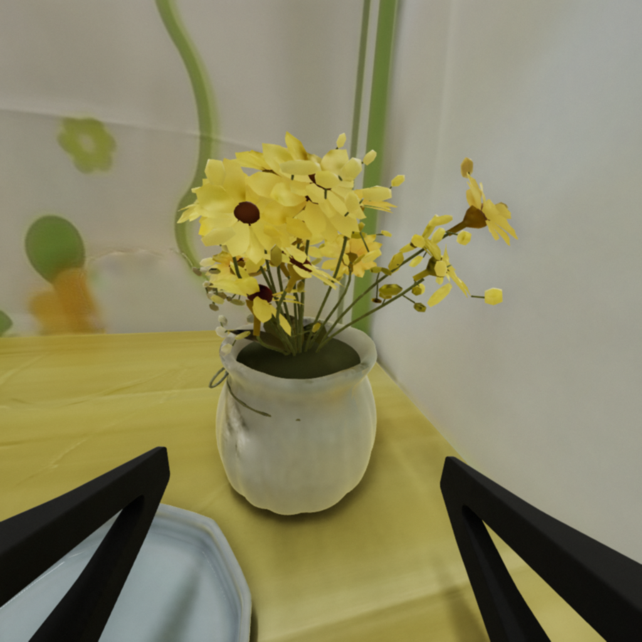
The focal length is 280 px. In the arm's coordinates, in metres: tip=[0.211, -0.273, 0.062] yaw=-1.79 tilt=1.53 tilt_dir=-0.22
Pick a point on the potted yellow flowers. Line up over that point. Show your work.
Potted yellow flowers: pixel (318, 446)
Going straight down, the gripper lands at: (302, 571)
Error right in the picture: about 0.004 m
Error up in the picture: about 0.021 m
Picture right, in the arm's axes = (cos(yaw), sin(yaw)) = (cos(-1.79), sin(-1.79)) = (-0.217, -0.976)
Picture up, in the arm's axes = (-sin(yaw), cos(yaw)) = (0.976, -0.217)
Move = error right * picture right + error up * picture up = 0.004 * (-0.217, -0.976) + 0.021 * (0.976, -0.217) = (0.020, -0.008) m
Goal = tip + move = (0.211, -0.273) + (0.020, -0.008) = (0.231, -0.281) m
Length of the move = sqrt(0.020^2 + (-0.008)^2) = 0.022 m
Lined up before the move (within 0.02 m)? 0.022 >= 0.02, so no
